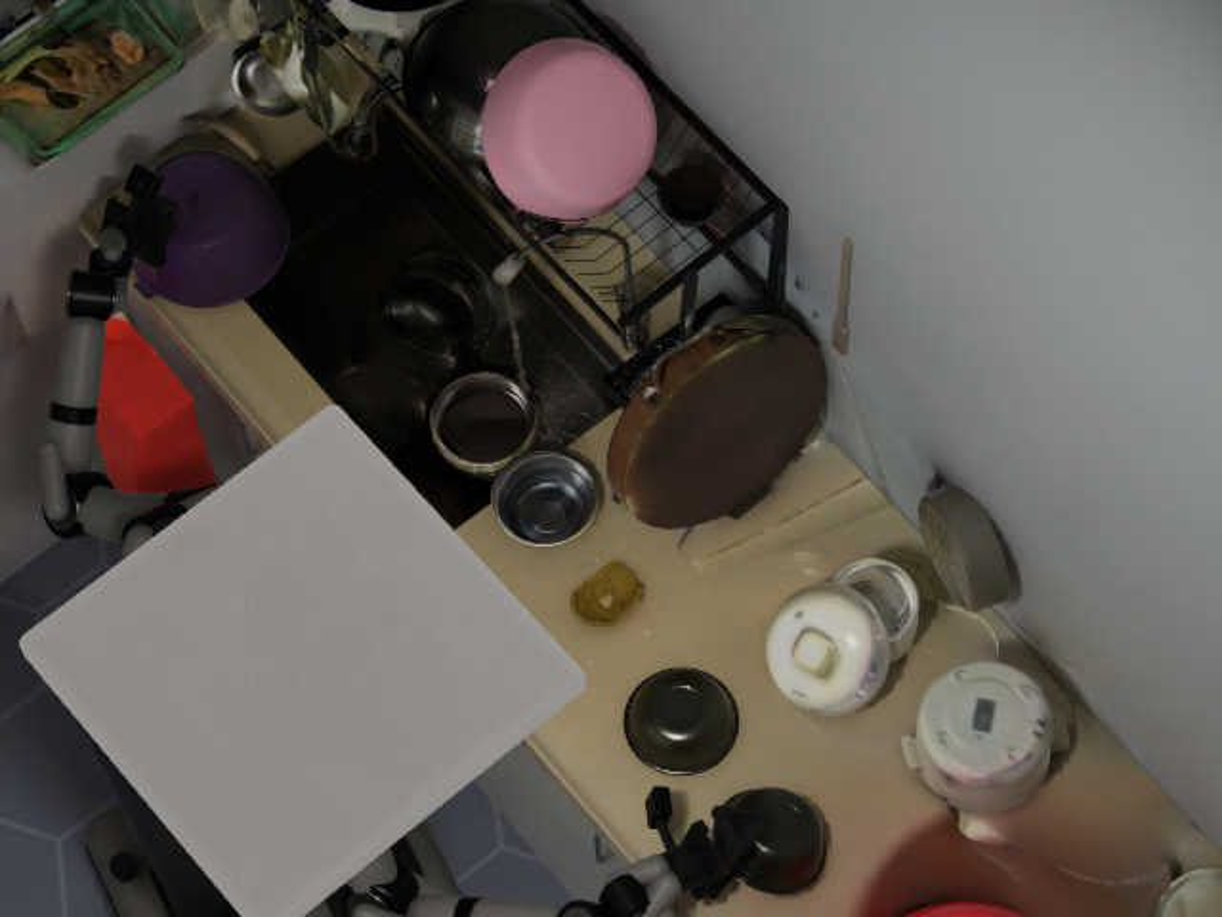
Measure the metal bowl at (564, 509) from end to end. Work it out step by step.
Actual size ≈ 14.4 cm
Opposite edges: (497, 521), (591, 474)
Size in the image = sqrt((591 - 497)^2 + (521 - 474)^2) = 105 px
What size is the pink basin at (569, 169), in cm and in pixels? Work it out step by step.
Actual size ≈ 22.3 cm
Opposite edges: (504, 192), (629, 66)
Size in the image = sqrt((629 - 504)^2 + (192 - 66)^2) = 177 px
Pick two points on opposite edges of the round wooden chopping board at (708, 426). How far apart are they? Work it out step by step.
Actual size ≈ 32.3 cm
Opposite edges: (627, 508), (801, 333)
Size in the image = sqrt((801 - 627)^2 + (508 - 333)^2) = 247 px
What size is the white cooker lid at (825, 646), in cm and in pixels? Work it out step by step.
Actual size ≈ 17.1 cm
Opposite edges: (792, 596), (864, 704)
Size in the image = sqrt((864 - 792)^2 + (704 - 596)^2) = 130 px
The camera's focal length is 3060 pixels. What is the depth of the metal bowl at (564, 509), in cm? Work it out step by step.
Depth = focal length * actual size / size in the image = 3060 * 14.4 / 105 = 419.7 cm
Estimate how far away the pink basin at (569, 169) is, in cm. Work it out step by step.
Depth = focal length * actual size / size in the image = 3060 * 22.3 / 177 = 385.5 cm
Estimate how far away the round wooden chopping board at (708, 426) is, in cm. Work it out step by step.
Depth = focal length * actual size / size in the image = 3060 * 32.3 / 247 = 400.2 cm
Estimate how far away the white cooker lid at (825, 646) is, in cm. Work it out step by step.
Depth = focal length * actual size / size in the image = 3060 * 17.1 / 130 = 402.5 cm
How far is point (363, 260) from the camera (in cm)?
464.9
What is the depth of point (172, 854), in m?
4.221
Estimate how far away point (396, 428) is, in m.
4.522
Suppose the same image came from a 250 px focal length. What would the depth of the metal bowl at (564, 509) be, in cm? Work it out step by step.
Depth = focal length * actual size / size in the image = 250 * 14.4 / 105 = 34.3 cm
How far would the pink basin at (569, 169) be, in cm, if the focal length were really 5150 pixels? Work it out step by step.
Depth = focal length * actual size / size in the image = 5150 * 22.3 / 177 = 648.8 cm
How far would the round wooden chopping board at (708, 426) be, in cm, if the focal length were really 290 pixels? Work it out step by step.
Depth = focal length * actual size / size in the image = 290 * 32.3 / 247 = 37.9 cm
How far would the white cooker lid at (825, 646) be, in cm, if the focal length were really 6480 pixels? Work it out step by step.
Depth = focal length * actual size / size in the image = 6480 * 17.1 / 130 = 852.4 cm
